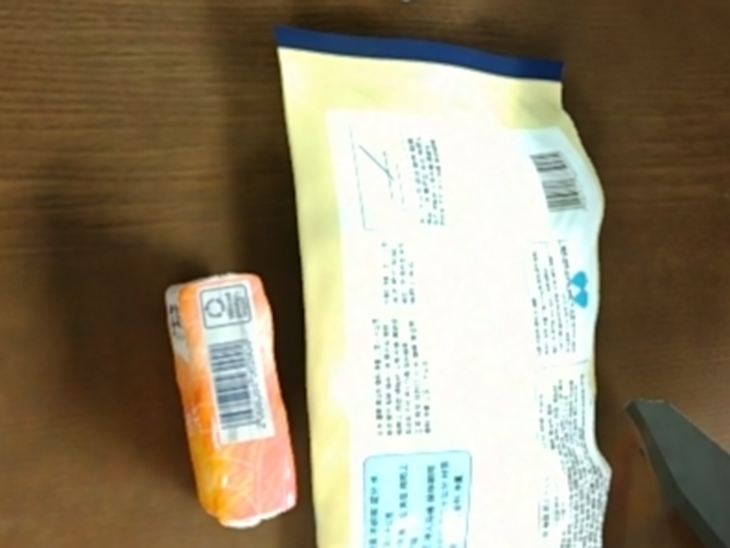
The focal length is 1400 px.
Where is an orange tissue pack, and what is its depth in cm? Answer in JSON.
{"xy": [229, 416], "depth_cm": 41.2}
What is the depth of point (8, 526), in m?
0.430
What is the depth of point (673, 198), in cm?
56.1
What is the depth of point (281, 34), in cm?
46.3
